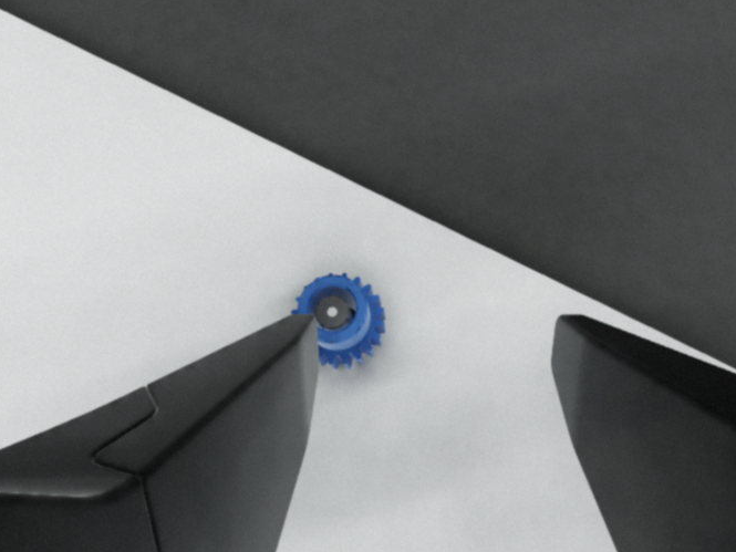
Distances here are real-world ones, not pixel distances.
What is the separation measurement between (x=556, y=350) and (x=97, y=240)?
0.401 feet

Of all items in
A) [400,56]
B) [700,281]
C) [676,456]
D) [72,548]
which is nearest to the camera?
[72,548]

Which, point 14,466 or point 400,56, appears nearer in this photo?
point 14,466

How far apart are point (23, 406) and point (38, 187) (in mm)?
59

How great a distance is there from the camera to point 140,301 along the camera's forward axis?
0.466 feet

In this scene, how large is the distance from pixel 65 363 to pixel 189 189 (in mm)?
55

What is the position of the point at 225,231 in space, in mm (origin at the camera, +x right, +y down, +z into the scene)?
(-38, -12, 146)

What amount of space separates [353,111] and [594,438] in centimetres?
12.1

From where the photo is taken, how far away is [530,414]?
0.128m

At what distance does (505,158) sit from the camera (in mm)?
154

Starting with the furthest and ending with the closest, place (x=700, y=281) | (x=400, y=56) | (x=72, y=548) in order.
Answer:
1. (x=400, y=56)
2. (x=700, y=281)
3. (x=72, y=548)

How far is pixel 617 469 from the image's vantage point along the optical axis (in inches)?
2.56

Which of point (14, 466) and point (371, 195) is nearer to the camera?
point (14, 466)

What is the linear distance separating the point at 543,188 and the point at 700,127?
0.170 feet

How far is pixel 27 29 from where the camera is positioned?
16.9 centimetres

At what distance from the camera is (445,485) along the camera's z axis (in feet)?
0.408

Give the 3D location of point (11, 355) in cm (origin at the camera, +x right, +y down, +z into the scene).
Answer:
(-8.9, 2.0, 14.0)

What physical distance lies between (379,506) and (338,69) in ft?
0.413

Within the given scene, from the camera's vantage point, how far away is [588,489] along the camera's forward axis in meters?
0.122

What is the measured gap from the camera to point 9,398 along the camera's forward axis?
137mm

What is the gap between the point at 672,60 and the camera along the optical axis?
0.160 m

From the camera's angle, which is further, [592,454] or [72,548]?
[592,454]

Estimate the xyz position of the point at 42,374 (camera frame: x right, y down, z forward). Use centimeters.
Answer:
(-8.1, 2.5, 13.8)
